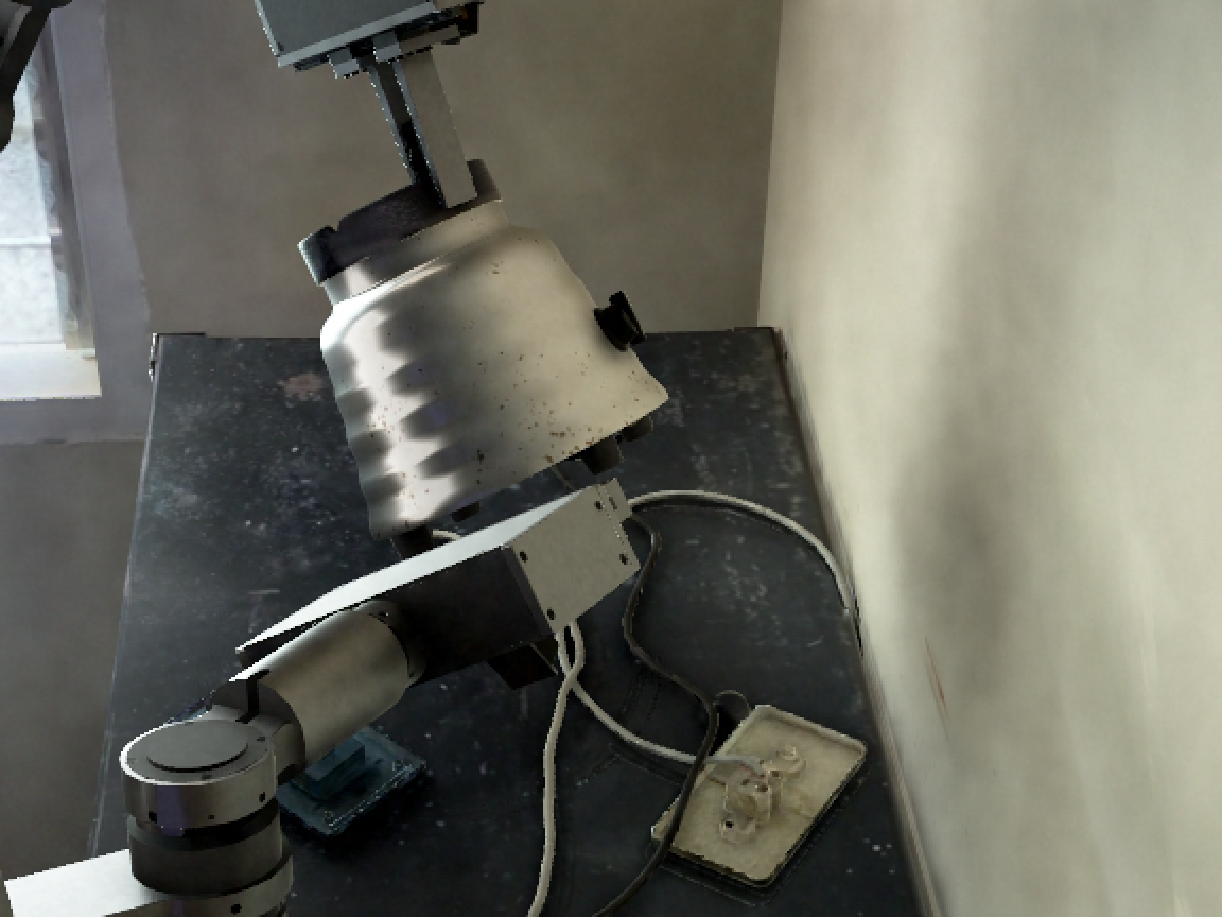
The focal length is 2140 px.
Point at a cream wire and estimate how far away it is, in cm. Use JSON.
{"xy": [561, 701], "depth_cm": 121.9}
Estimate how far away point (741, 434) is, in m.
1.439
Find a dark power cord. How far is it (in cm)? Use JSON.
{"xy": [675, 680], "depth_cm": 123.2}
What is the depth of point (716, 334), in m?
1.529
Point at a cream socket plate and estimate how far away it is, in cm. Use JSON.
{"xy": [805, 752], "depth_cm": 120.1}
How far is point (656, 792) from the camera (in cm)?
117.7
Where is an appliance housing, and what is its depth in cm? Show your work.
Position in the image: (459, 393)
Edge pixels: (396, 191), (528, 477)
Apparent size = √((528 - 396)² + (477 - 191)²) = 315 px
True size ≈ 16.7 cm
Depth = focal length × true size / apparent size = 2140 × 16.7 / 315 = 113.5 cm
